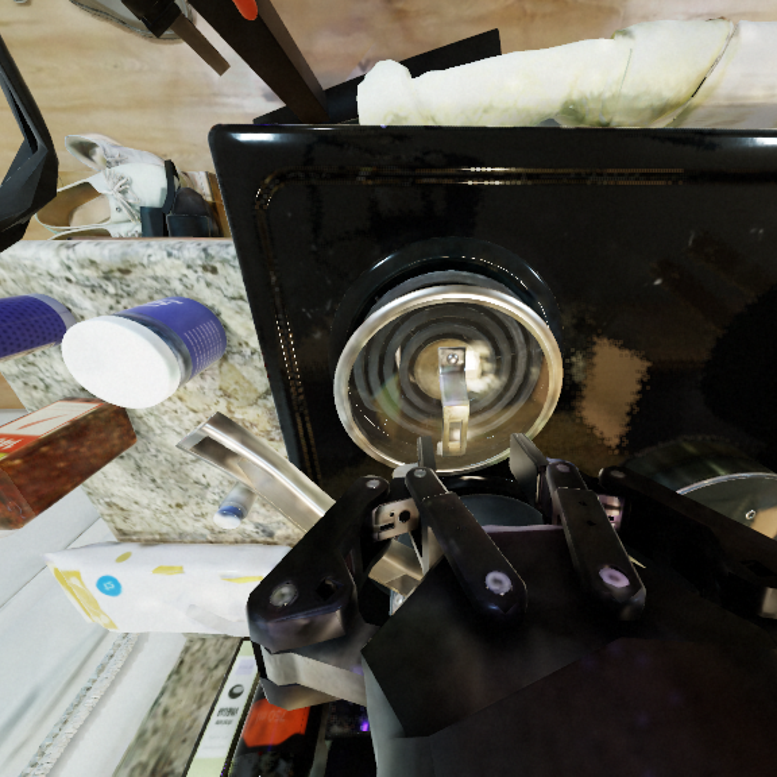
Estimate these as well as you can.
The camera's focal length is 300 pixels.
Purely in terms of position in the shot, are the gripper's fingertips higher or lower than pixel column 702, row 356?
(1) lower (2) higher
1
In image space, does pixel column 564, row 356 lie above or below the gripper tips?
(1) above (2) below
1
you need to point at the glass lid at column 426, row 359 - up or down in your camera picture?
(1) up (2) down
1
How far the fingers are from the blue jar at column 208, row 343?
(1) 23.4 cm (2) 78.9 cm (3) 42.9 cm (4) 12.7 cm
1
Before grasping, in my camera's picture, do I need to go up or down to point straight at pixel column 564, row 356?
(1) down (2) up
2
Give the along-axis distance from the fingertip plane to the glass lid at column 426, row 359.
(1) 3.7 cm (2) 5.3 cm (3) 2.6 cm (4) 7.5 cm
2
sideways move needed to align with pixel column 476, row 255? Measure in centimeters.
Right by 1.3 cm
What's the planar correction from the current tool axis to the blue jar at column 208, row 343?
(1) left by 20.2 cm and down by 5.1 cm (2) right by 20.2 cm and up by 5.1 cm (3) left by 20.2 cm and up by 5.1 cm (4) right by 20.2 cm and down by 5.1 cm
3
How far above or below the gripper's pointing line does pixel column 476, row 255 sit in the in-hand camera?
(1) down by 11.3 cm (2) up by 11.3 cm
2
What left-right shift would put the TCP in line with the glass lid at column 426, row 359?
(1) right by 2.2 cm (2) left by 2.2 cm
2
